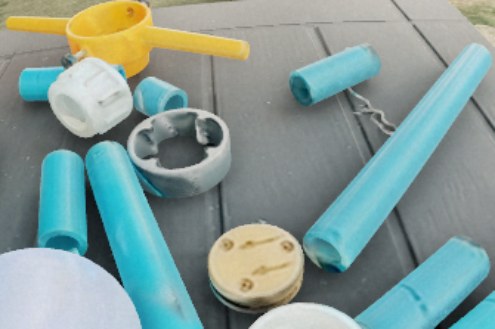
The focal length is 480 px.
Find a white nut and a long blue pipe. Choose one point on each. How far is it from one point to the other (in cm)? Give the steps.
White nut: at (99, 87), depth ~ 24.1 cm
Long blue pipe: at (435, 112), depth ~ 22.4 cm
Difference in the image plane ~ 17.0 cm
Depth difference = 24.1 - 22.4 = 1.7 cm
Distance = sqrt(difference in the image plane**2 + depth difference**2) = sqrt(17.0**2 + 1.7**2) = 17.1 cm
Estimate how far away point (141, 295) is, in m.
0.162
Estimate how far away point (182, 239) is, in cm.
20.6
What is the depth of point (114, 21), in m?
0.328
